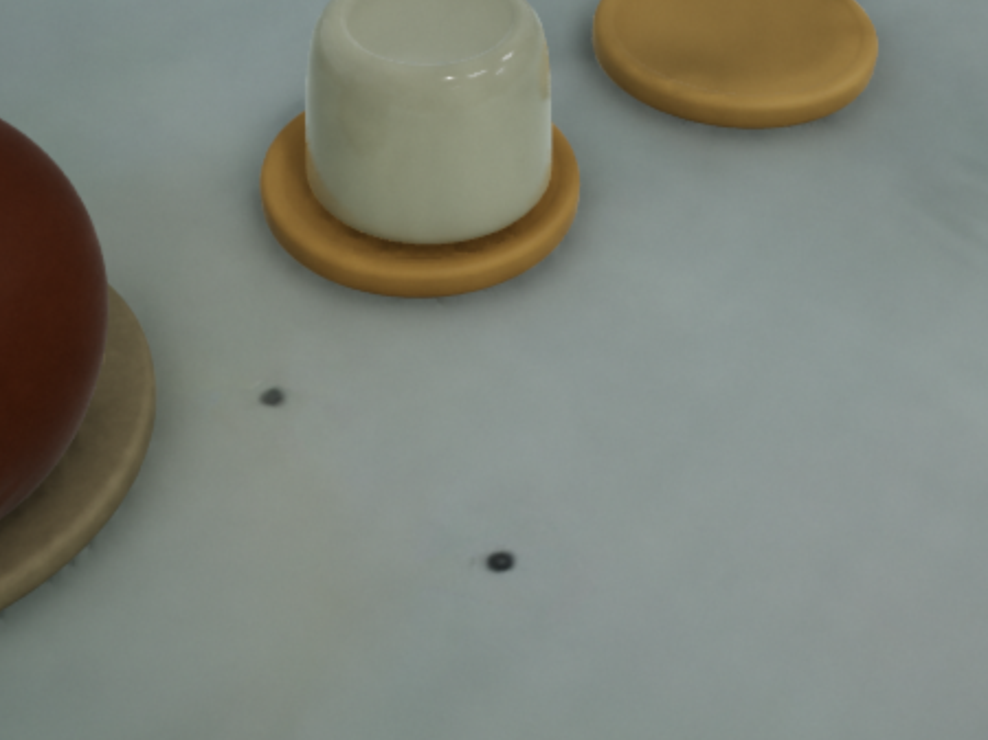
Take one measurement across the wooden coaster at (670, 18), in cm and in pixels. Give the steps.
True span ~ 7.3 cm
Edges: (593, 42), (878, 42)
Span in the image = 878 - 593 = 285 px
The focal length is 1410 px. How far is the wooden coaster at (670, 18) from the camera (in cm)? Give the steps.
Distance from the camera = focal length * true span / span in the image = 1410 * 7.3 / 285 = 36.1 cm
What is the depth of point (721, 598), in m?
0.245
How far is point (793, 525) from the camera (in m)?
0.257
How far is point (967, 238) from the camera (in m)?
0.317
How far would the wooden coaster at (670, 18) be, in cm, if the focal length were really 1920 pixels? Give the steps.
Distance from the camera = focal length * true span / span in the image = 1920 * 7.3 / 285 = 49.2 cm
